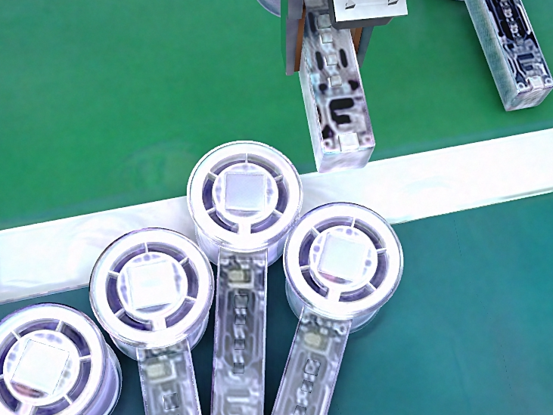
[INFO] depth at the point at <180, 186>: 18.3 in
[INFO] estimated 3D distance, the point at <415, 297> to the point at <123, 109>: 8.4 in
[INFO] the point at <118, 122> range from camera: 19.0 in
